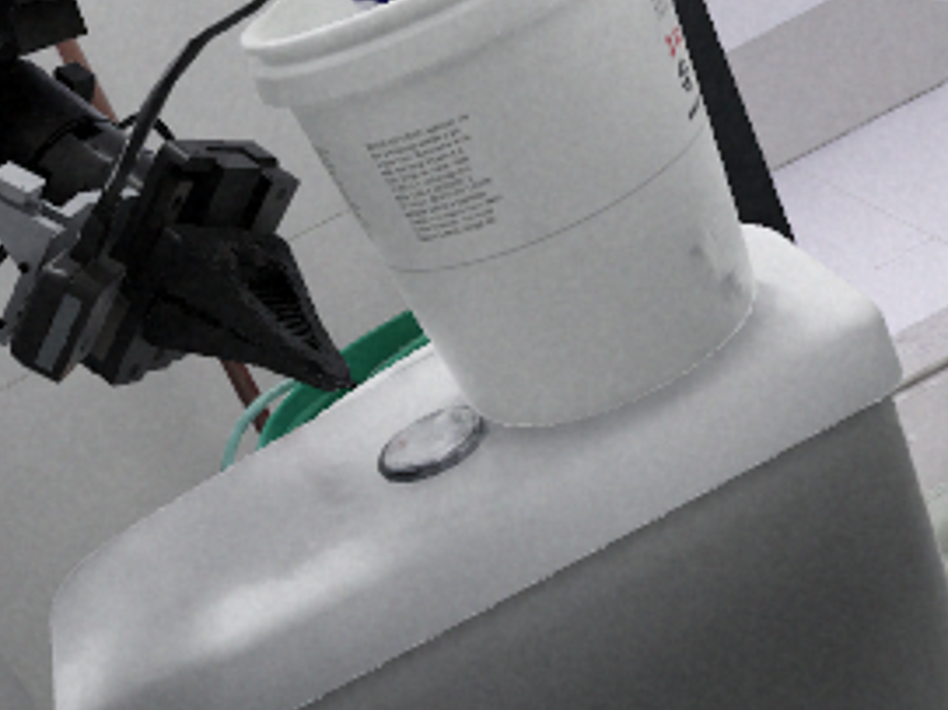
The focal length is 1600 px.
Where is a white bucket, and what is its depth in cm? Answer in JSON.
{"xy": [582, 292], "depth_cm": 58.4}
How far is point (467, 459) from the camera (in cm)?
63.0
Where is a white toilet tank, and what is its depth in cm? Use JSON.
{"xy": [613, 690], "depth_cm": 64.2}
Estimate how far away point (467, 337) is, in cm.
61.1
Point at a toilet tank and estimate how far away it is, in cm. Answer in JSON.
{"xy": [491, 515], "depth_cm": 59.7}
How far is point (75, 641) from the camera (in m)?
0.646
